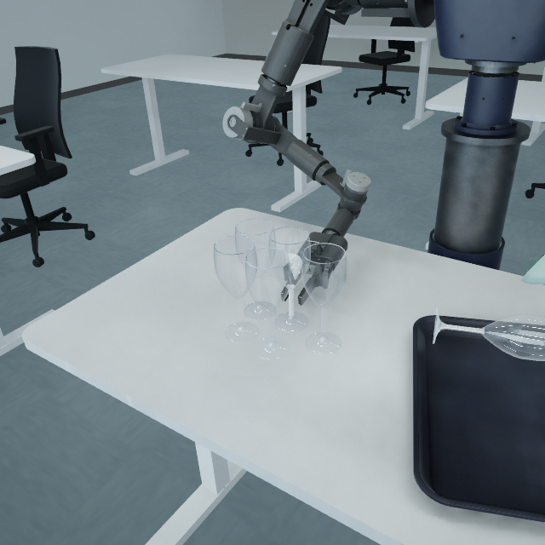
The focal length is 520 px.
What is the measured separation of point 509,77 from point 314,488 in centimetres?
89.1

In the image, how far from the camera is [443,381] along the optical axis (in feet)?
2.872

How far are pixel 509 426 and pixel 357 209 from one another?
1.978 ft

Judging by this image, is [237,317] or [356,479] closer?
[356,479]

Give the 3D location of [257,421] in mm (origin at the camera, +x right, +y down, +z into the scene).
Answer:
(-23, 233, 821)

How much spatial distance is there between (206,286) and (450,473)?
25.29 inches

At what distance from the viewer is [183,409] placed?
850mm

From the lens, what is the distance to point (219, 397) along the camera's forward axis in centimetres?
86.9

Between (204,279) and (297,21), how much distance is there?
636 mm

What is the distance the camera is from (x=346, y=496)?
70.1cm

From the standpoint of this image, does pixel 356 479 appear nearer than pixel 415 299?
Yes

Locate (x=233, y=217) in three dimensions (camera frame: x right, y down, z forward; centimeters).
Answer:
(-10.9, -15.5, 147.5)

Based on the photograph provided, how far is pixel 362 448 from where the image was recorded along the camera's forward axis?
76.7 centimetres

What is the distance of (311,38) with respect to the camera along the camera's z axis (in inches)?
47.88

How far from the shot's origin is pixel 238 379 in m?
0.905

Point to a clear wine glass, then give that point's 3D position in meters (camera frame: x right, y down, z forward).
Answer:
[530,336], at (0.429, 0.107, 0.869)

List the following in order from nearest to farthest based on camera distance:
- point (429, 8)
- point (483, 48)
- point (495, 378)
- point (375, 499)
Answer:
1. point (375, 499)
2. point (495, 378)
3. point (483, 48)
4. point (429, 8)

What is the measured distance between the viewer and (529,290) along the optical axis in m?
1.099
